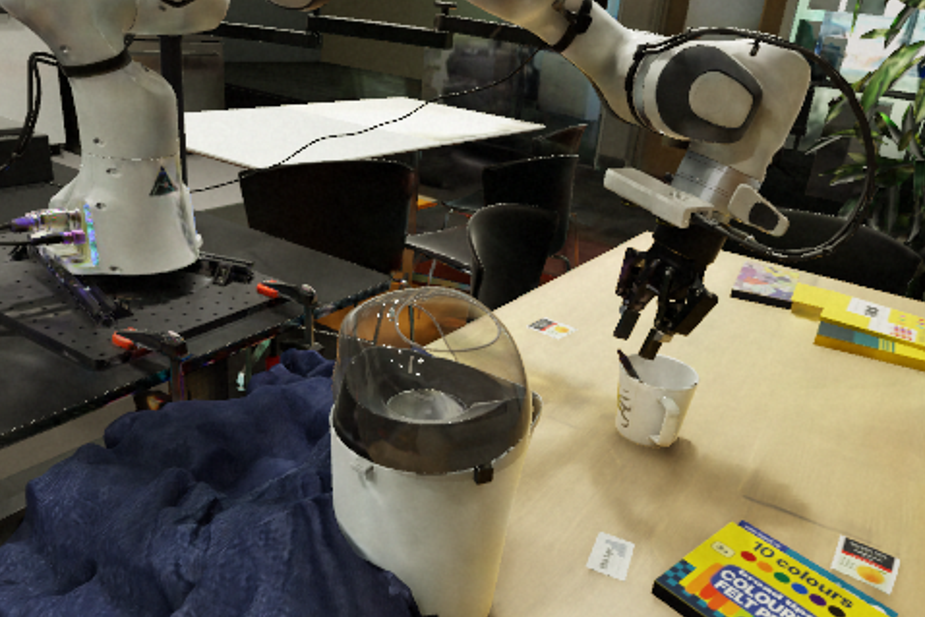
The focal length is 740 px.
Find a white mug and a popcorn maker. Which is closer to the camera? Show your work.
White mug: at (643, 403), depth ≈ 87.0 cm
Popcorn maker: at (434, 525), depth ≈ 51.4 cm
Comparison: 51.4 < 87.0
Closer: popcorn maker
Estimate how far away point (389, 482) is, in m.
0.499
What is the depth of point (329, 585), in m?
0.535
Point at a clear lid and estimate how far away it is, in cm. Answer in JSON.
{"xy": [478, 387], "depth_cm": 48.0}
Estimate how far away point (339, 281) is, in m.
1.116
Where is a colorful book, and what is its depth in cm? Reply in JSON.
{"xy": [749, 281], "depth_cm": 146.5}
